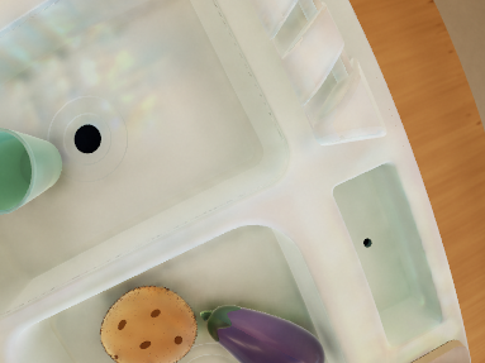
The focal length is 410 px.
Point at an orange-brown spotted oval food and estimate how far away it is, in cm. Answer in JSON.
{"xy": [167, 332], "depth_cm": 21.4}
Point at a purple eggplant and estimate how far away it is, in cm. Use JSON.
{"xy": [269, 353], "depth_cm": 21.7}
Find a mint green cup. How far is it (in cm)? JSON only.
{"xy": [1, 158], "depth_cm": 19.3}
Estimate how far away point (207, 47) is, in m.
0.21
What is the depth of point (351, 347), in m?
0.20
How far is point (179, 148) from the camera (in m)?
0.22
